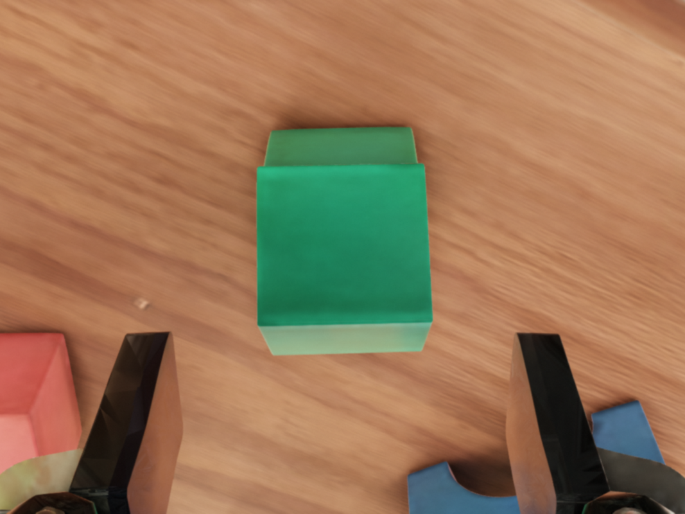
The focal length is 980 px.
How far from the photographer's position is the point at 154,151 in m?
0.20

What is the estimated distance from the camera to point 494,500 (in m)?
0.23

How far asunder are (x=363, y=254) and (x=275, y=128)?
46 millimetres

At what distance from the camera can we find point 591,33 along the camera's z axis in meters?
0.19

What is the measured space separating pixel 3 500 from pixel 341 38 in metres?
0.11

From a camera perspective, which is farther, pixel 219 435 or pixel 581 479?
pixel 219 435

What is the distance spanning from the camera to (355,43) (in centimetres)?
19.1

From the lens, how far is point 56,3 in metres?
0.19

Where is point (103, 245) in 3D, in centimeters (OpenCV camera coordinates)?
(-5.2, -0.2, 21.4)

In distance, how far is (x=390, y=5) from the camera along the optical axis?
0.19 meters

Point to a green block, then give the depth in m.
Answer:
[360, 237], 0.166 m

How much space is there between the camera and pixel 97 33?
0.19 meters

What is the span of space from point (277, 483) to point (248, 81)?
4.18 inches

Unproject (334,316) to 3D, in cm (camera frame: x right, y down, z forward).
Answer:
(-0.1, 1.0, 16.3)

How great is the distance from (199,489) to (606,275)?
114mm

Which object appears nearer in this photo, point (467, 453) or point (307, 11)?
point (307, 11)

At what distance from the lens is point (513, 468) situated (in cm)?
15.2

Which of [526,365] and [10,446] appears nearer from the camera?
[526,365]
